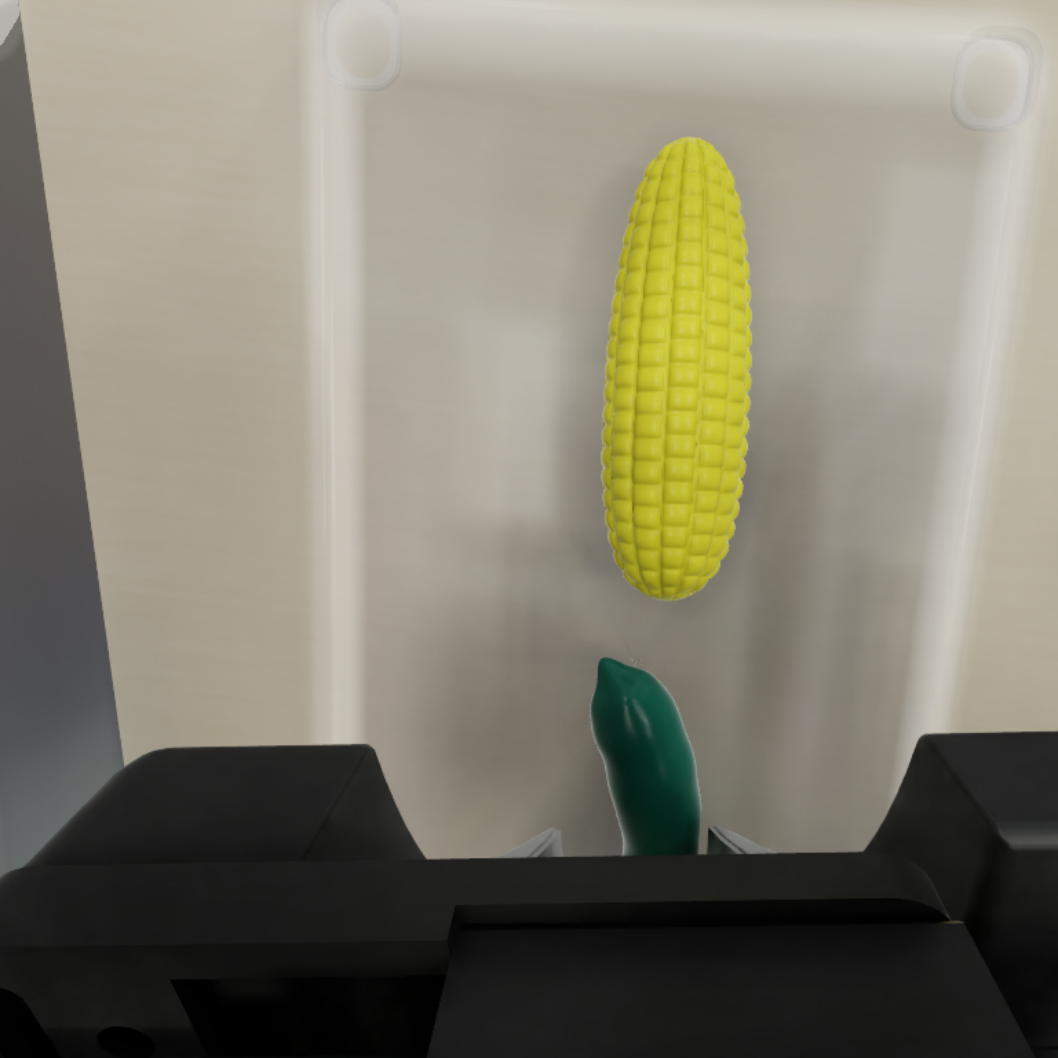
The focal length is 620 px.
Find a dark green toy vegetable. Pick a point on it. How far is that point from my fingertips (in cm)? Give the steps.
Where the fingertips would meet: pixel (634, 843), depth ≈ 14.8 cm
Dark green toy vegetable: pixel (670, 801), depth ≈ 13.8 cm
Forward = object depth - fingertip depth = 13.8 - 14.8 = -1.0 cm
Right of the fingertips ≈ 0.8 cm
Down from the fingertips ≈ -1.5 cm
Total distance = √(forward² + right² + down²) = √((-1.0)² + 0.8² + (-1.5)²) = 2.0 cm
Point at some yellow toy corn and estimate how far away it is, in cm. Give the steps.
Location: (690, 484)
Edges: (665, 600), (692, 137)
Size in the image = √((692 - 665)² + (600 - 137)²) = 464 px
Physical size ≈ 8.9 cm
Depth = focal length × physical size / size in the image = 620 × 8.9 / 464 = 11.9 cm
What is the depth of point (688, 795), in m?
0.140
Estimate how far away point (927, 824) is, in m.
0.048
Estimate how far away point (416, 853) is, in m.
0.058
